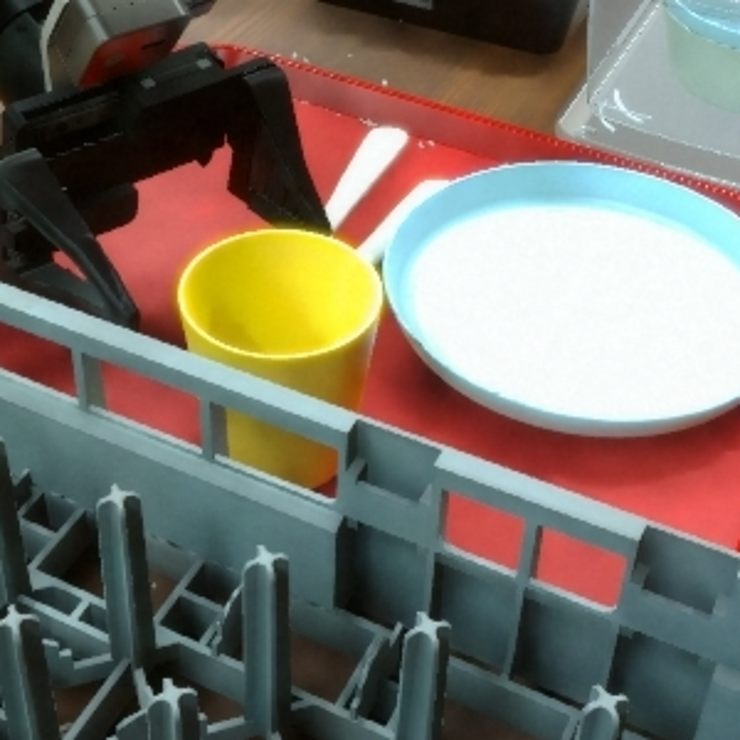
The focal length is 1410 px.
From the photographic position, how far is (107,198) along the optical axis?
597 mm

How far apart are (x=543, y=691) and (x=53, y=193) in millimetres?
259

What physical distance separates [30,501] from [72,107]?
0.161 metres

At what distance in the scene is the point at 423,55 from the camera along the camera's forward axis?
0.838 m

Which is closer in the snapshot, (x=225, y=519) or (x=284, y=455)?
(x=225, y=519)

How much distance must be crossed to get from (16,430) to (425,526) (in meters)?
0.165

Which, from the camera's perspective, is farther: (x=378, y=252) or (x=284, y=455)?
(x=378, y=252)

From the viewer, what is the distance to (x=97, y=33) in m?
0.505

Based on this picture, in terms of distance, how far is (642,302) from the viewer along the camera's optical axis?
659 millimetres

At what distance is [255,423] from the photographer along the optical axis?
526mm

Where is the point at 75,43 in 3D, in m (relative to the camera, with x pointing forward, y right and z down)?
(0.520, -0.111, -0.123)

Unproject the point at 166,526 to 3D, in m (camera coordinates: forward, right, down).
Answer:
(0.520, -0.075, 0.057)

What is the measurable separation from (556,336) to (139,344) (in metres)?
0.227

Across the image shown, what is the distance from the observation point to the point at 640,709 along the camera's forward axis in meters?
0.491

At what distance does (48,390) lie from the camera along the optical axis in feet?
1.687

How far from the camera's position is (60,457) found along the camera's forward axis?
524 mm
